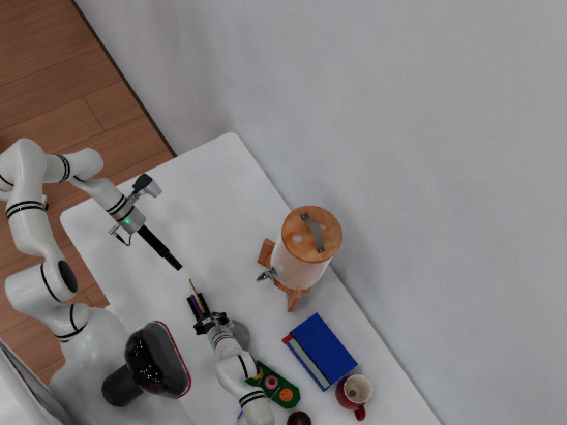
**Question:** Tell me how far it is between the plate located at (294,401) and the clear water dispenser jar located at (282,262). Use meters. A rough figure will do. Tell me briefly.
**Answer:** approx 0.4 m

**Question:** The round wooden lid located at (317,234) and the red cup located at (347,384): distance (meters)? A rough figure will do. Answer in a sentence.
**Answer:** I'd say 0.5 m.

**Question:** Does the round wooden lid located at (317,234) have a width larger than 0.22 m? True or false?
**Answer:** false

